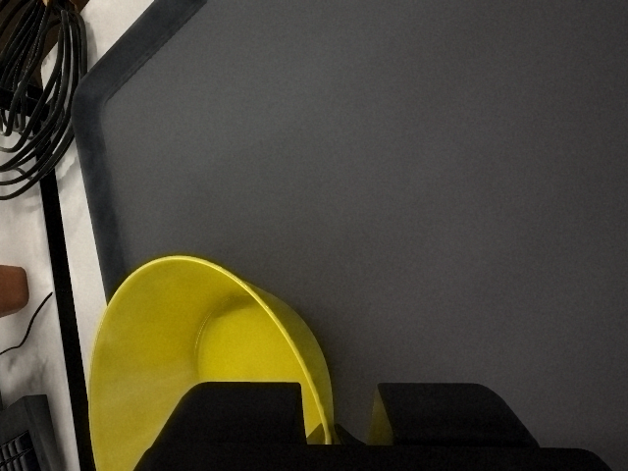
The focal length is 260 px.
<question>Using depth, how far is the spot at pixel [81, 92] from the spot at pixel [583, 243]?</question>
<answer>47.3 cm</answer>
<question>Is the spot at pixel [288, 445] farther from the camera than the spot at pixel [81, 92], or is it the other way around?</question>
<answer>the spot at pixel [81, 92]</answer>
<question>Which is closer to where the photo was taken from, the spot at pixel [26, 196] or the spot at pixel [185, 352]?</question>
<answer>the spot at pixel [185, 352]</answer>
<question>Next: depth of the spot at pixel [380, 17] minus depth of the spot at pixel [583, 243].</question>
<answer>4.7 cm</answer>
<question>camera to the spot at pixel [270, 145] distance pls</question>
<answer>21.4 cm</answer>
